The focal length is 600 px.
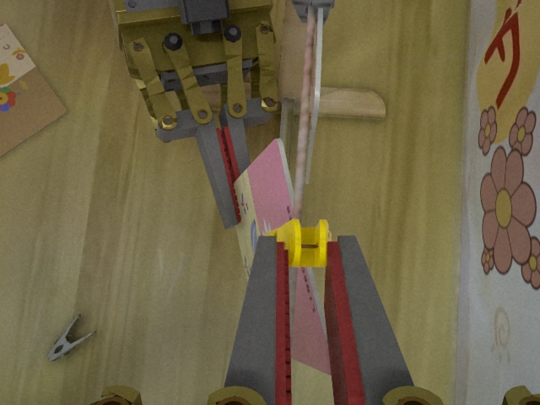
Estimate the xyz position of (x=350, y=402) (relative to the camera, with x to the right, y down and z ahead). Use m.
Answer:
(0.014, 0.035, 0.106)

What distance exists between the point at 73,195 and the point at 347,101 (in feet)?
1.073

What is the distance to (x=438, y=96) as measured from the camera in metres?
0.694

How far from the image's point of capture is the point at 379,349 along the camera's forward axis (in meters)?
0.116

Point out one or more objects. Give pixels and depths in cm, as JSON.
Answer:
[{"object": "grey clip", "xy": [63, 337], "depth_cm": 64.3}]

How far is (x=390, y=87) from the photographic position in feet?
2.282

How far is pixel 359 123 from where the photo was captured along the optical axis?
2.261 ft

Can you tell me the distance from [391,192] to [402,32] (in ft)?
0.634

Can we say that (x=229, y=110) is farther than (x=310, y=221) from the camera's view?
No

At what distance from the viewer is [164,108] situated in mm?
335

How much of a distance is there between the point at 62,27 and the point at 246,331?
0.676 m

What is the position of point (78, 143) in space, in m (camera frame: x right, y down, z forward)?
(-0.218, -0.068, 0.688)

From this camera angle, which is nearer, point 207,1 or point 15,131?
point 207,1

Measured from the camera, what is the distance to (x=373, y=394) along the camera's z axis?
0.105m

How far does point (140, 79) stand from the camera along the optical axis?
14.26 inches

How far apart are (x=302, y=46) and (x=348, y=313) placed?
0.416 meters

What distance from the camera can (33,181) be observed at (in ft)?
2.235

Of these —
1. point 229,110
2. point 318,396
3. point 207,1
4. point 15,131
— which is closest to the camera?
point 207,1
